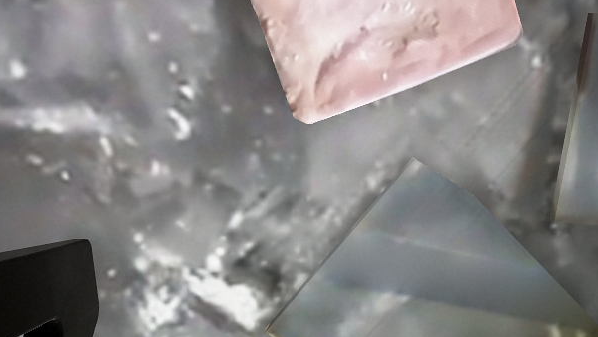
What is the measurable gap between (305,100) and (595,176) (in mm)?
92

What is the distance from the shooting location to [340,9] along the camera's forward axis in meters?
0.15

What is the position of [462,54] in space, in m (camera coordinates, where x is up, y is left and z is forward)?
(0.030, -0.044, 0.158)

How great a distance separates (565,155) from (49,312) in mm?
150

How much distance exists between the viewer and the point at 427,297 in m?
0.18

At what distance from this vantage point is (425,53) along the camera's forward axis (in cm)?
15.7

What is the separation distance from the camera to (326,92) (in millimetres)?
157

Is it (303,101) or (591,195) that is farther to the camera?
(591,195)

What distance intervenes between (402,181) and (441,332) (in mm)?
53

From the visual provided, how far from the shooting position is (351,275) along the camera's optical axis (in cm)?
17.9

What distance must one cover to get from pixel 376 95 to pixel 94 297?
0.303 feet

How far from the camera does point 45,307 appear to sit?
0.08 metres

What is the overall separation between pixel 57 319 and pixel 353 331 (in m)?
0.12

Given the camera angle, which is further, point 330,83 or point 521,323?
point 521,323

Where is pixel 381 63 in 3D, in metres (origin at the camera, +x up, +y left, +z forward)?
(0.028, -0.022, 0.156)

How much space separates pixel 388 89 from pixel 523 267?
7.4 cm

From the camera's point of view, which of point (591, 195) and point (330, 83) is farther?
point (591, 195)

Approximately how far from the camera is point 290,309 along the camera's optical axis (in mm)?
181

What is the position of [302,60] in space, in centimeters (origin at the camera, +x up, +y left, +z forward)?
(2.8, -0.1, 15.4)

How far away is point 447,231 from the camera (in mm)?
178

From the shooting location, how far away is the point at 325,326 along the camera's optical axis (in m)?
0.18
